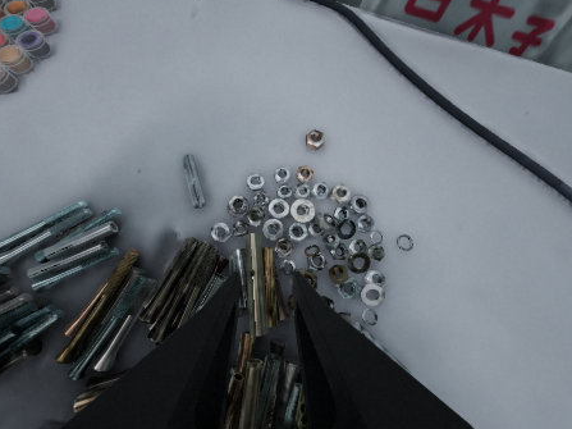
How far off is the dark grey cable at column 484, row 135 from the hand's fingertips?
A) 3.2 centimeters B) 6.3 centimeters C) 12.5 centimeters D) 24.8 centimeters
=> D
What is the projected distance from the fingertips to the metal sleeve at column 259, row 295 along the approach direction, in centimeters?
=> 1.3 centimeters.
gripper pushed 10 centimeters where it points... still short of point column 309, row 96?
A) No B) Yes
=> B
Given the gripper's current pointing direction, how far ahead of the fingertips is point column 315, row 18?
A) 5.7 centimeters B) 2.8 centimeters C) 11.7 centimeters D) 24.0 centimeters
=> D
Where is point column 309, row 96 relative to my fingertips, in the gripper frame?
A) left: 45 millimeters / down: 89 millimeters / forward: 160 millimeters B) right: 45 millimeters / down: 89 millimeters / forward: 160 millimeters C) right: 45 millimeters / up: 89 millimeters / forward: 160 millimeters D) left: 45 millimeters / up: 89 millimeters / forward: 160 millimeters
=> C
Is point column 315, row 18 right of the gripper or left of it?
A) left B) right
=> B
